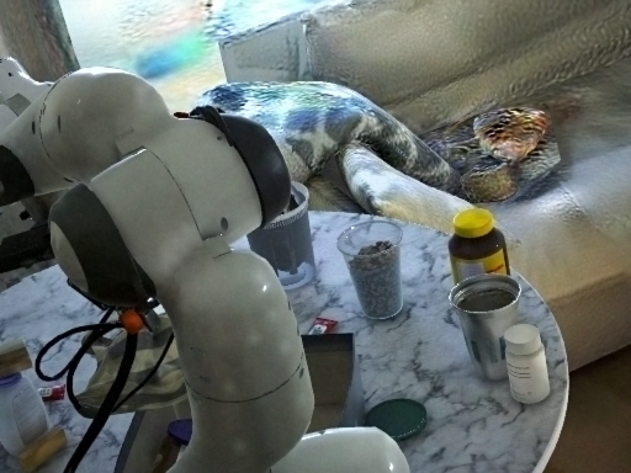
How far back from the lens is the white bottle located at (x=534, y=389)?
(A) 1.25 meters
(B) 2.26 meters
B
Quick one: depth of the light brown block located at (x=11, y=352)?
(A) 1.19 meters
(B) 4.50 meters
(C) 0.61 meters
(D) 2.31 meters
D
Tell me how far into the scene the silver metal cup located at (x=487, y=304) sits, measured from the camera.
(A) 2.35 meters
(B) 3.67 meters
A
